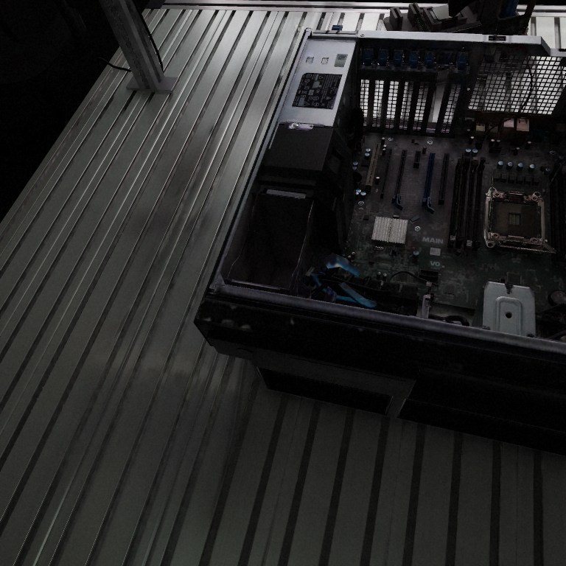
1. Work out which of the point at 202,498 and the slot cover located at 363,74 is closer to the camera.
the point at 202,498
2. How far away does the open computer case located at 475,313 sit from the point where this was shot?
about 0.478 m
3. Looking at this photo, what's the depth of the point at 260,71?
about 0.853 m
